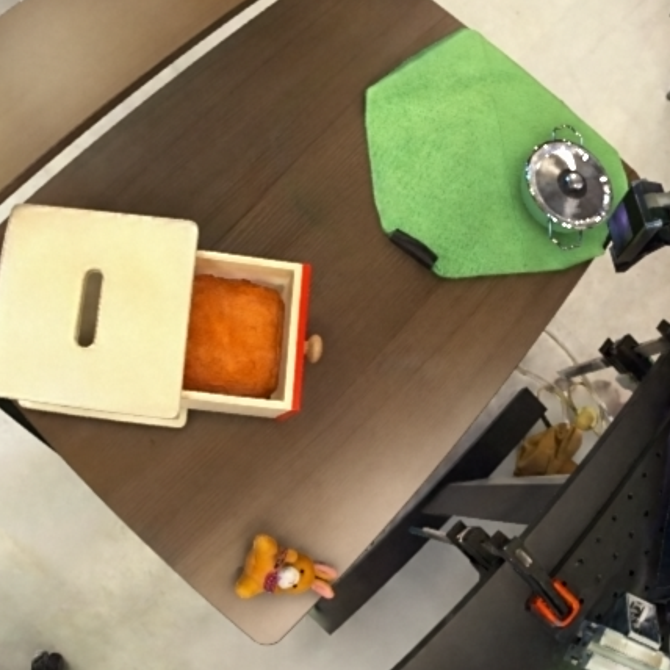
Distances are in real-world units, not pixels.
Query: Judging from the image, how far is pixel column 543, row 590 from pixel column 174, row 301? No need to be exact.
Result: about 0.37 m
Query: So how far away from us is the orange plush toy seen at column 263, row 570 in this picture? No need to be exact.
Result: about 0.51 m
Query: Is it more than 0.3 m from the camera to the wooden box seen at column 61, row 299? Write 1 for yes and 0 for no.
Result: 1
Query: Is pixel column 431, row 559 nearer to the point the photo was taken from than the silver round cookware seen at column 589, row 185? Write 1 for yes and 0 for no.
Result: 0
